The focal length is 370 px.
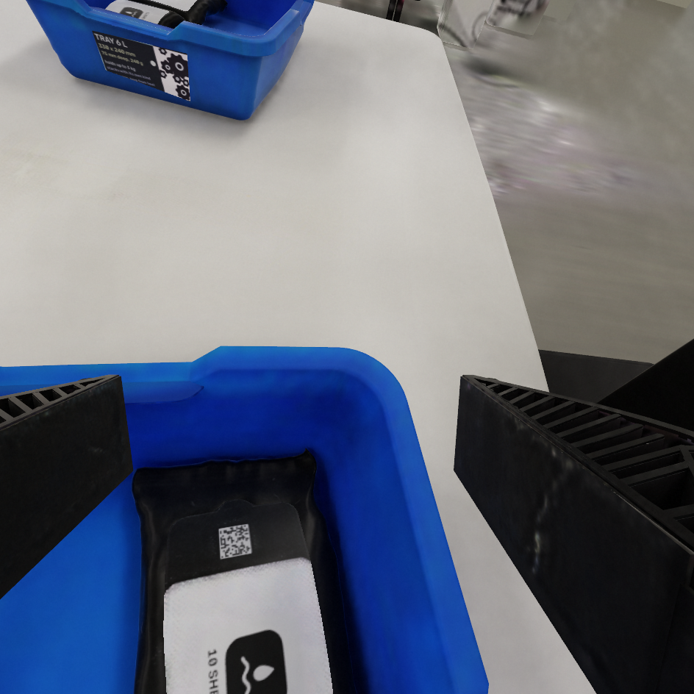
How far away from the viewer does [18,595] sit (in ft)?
0.480

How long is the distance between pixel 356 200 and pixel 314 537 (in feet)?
0.969

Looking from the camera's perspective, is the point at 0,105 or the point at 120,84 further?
the point at 120,84

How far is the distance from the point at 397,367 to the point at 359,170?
0.762 feet

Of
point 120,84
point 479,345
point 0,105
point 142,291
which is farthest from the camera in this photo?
point 120,84

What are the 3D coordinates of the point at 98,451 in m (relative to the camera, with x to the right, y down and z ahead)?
(-0.054, 0.023, 0.079)

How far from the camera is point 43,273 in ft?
0.788

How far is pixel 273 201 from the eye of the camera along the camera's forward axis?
0.329 m

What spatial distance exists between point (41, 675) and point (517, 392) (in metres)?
0.200

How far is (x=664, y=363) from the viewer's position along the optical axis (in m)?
0.628

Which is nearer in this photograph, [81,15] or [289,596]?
[289,596]

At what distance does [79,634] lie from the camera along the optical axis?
0.471 ft

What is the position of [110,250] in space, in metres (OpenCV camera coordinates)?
(-0.168, -0.068, 0.262)

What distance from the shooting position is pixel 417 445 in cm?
13.7

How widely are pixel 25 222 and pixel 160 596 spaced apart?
0.902 feet

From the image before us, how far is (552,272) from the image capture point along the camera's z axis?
1.656m

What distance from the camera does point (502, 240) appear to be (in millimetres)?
363

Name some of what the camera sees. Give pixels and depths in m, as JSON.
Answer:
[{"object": "black packet", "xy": [219, 653], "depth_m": 0.124}]
